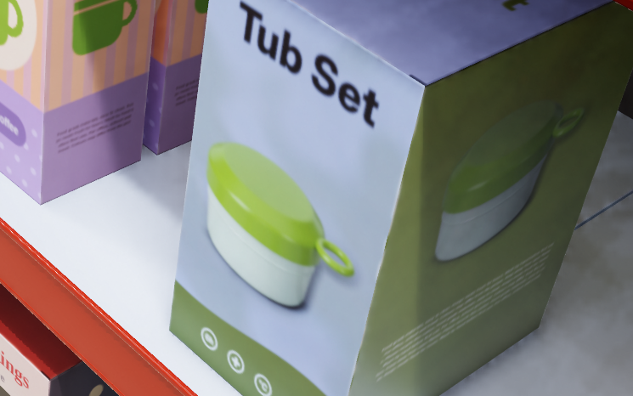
Query: From where this photo was taken, how far away is the surface at (589, 126) in millimetres? Format: JSON
Result: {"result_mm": 729}
Query: From where this photo was taken, how far away is the surface at (396, 60) in millimetres? Format: JSON
Result: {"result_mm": 582}
Query: From where this photo was taken, how far away is the surface at (477, 67) in millimetres? Format: JSON
Result: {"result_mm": 595}
